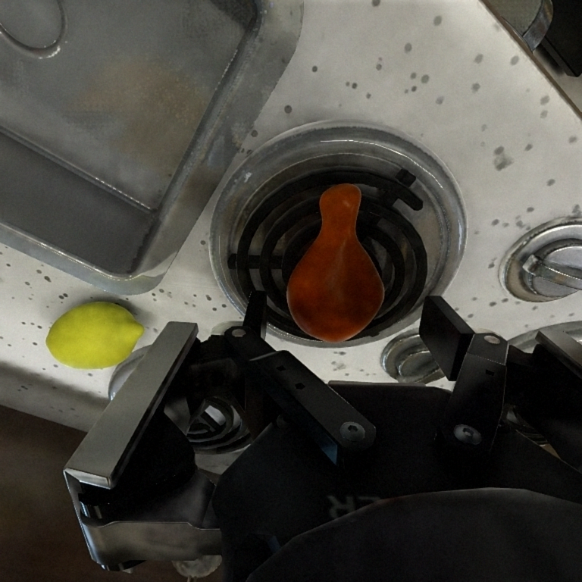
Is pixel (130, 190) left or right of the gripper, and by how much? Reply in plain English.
In the left-right direction, pixel (130, 190) is displaced from the claw by 137 mm left.
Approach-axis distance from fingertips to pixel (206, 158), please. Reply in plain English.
Along the tool axis, pixel (206, 158) sits beyond the tool tip by 14 mm.
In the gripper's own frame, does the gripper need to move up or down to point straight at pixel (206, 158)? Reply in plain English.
In the gripper frame, the vertical direction toward pixel (206, 158) is up.
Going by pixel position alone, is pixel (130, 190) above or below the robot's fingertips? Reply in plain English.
Pixel (130, 190) appears above the robot's fingertips in the image.
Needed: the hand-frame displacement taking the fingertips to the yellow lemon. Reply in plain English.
In gripper coordinates, the offset from the fingertips to the yellow lemon is 131 mm left, 20 mm down and 5 mm forward.
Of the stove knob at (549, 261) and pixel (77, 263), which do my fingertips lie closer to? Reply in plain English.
For the stove knob at (549, 261) versus pixel (77, 263), the item nearer the tool tip is the stove knob at (549, 261).
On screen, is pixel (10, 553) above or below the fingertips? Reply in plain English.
Pixel (10, 553) appears below the fingertips in the photo.
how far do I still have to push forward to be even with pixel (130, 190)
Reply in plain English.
The approach depth from the fingertips to pixel (130, 190) is about 93 mm.
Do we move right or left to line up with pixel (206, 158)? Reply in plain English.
Aligning the TCP with pixel (206, 158) requires a shift to the left.
